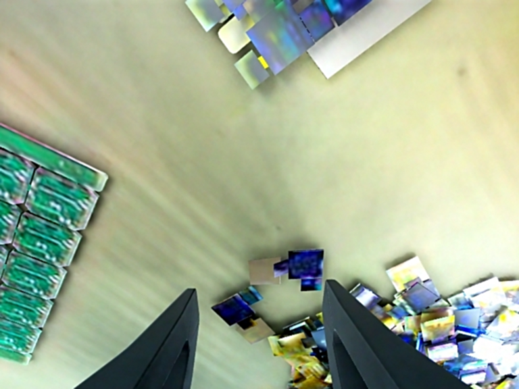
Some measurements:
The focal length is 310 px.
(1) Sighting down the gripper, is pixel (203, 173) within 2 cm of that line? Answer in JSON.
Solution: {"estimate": false}
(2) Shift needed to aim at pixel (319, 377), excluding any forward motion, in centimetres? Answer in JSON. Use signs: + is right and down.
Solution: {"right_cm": 2.6, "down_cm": 5.9}
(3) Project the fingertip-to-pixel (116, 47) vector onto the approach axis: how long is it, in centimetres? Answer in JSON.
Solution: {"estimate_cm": 1.4}
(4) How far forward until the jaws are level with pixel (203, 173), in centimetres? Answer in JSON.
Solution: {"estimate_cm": 1.4}
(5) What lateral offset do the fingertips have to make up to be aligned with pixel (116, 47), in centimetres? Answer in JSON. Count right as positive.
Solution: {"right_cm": -3.7}
